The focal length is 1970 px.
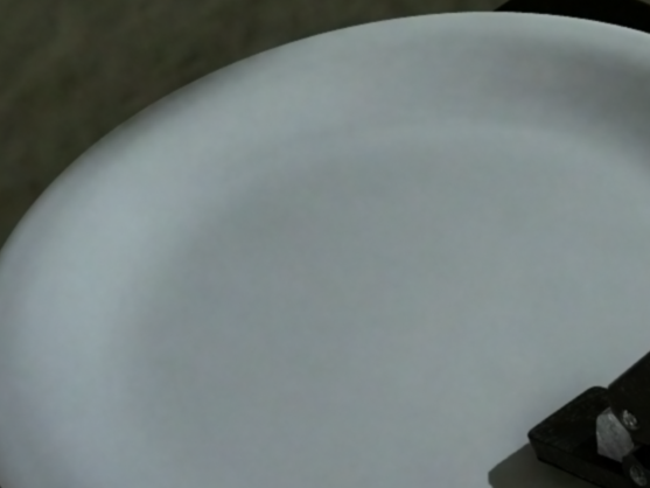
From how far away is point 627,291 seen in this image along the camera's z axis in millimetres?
482

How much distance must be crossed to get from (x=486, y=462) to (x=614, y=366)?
0.041 meters

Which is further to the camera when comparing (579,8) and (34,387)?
(579,8)

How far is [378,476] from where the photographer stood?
0.450m

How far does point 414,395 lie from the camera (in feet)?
1.537

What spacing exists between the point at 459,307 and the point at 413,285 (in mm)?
15

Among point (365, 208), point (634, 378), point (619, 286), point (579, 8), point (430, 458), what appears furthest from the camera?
point (579, 8)

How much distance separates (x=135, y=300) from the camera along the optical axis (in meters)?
0.512

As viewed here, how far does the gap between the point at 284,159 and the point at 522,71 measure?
70 mm

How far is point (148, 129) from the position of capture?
1.785 ft

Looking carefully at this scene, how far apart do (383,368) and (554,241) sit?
2.33 inches

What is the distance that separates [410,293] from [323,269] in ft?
0.086

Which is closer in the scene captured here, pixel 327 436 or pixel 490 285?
pixel 327 436

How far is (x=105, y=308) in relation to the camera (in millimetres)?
509

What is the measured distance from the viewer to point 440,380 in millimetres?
471

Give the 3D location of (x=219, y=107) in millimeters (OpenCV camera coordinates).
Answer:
(-29, -38, 550)

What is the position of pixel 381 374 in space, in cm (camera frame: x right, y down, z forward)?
(1.4, 3.1, 47.6)

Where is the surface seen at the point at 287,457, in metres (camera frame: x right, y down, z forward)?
(-0.009, 0.050, 0.460)

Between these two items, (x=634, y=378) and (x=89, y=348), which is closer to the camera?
(x=634, y=378)

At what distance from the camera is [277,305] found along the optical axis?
502mm

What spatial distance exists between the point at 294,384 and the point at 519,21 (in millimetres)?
136

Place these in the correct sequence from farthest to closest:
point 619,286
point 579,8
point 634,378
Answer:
point 579,8
point 619,286
point 634,378

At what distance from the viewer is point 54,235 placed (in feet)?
1.695
